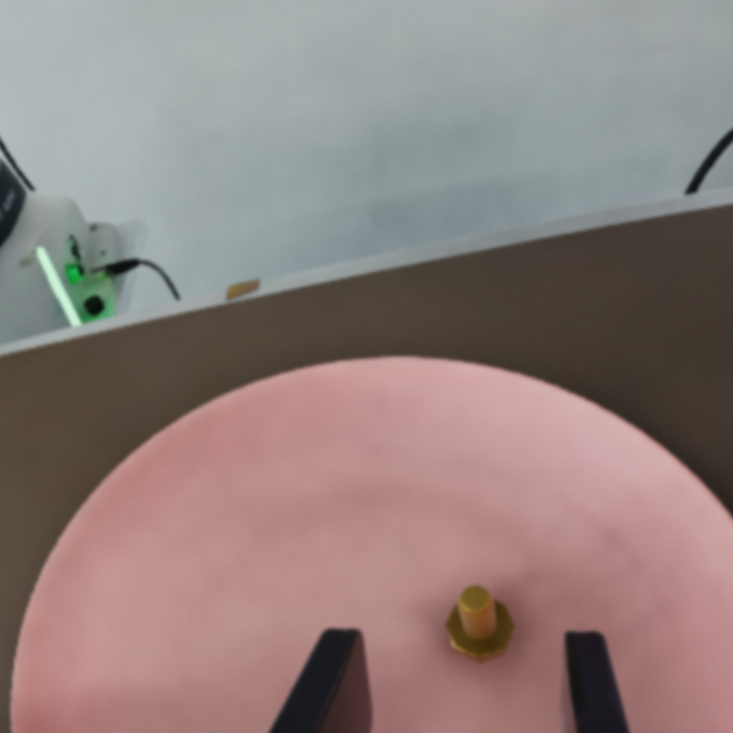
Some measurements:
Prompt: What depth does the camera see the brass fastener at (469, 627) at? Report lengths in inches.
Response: 5.1 in

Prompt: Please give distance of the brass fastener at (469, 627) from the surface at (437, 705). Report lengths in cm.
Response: 2.7 cm

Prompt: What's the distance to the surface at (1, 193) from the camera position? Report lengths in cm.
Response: 34.5 cm

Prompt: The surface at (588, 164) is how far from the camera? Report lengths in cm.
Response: 89.9 cm

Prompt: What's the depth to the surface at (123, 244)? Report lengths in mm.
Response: 518 mm

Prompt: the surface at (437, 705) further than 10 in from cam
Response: no

